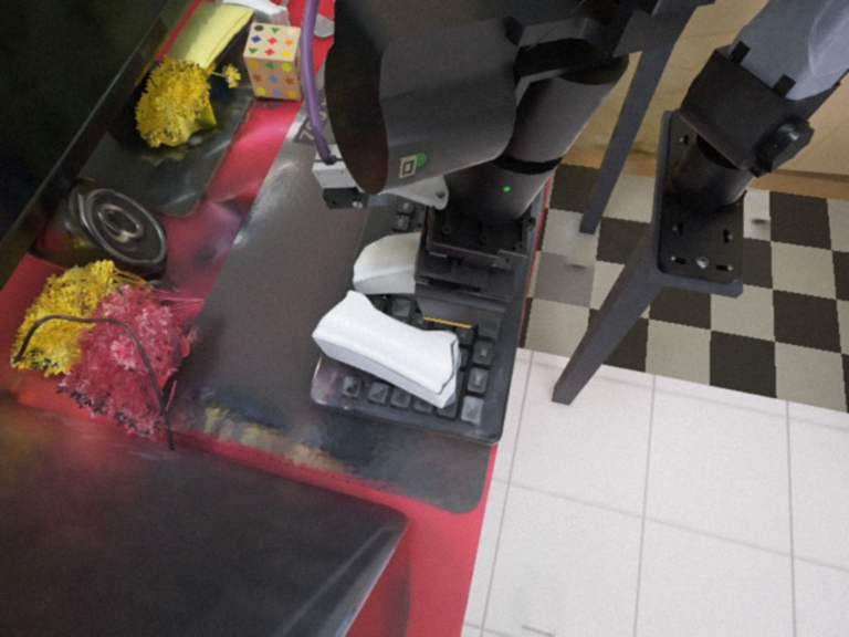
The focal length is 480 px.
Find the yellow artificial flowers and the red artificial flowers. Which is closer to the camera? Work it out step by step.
Yellow artificial flowers: at (167, 121), depth ≈ 51.1 cm
Red artificial flowers: at (117, 385), depth ≈ 35.7 cm
Comparison: 35.7 < 51.1
Closer: red artificial flowers
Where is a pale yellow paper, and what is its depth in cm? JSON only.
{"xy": [220, 29], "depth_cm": 54.0}
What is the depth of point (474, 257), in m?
0.280
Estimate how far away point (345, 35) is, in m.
0.167
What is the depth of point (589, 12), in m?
0.173
